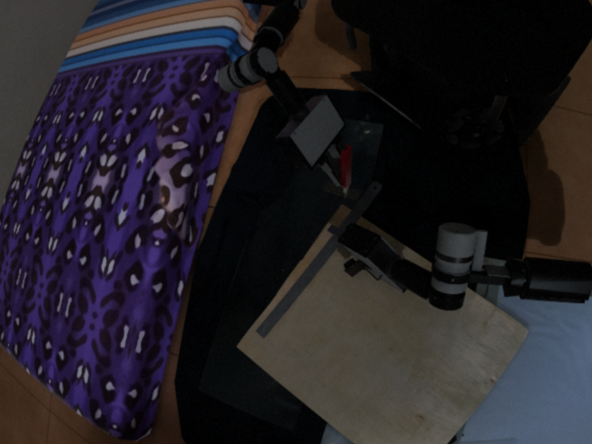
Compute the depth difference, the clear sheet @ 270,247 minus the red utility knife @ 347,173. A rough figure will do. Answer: 11 cm
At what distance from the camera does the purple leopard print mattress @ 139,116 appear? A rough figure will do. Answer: 87 cm
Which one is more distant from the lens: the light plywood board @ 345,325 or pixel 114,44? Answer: pixel 114,44
